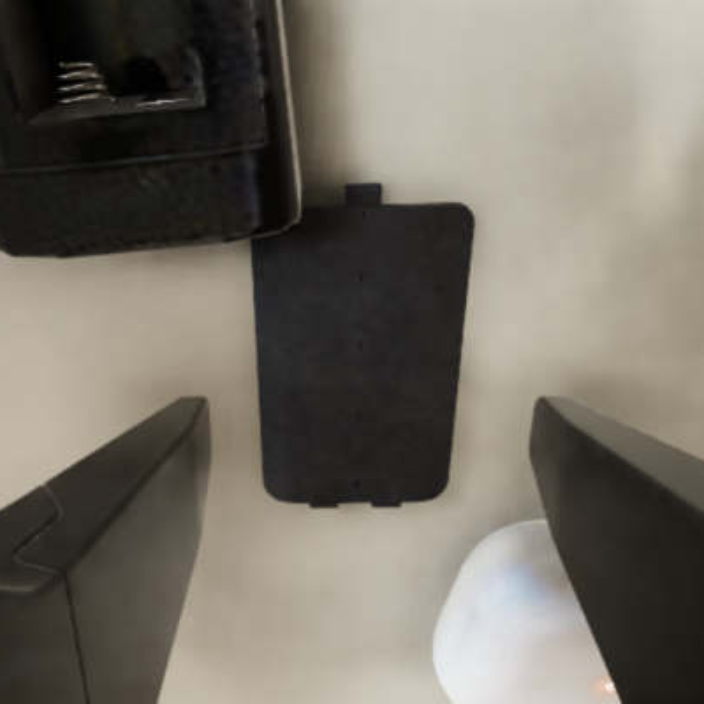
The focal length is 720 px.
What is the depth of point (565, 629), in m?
0.127
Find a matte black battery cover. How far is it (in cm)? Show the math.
Position in the image: (381, 352)
Opposite edges: (255, 345), (462, 345)
Apparent size = 462 - 255 = 207 px
Real size ≈ 3.5 cm
Distance from the camera = focal length * real size / apparent size = 720 * 3.5 / 207 = 12.2 cm
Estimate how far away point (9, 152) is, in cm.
8.9
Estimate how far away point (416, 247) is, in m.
0.112
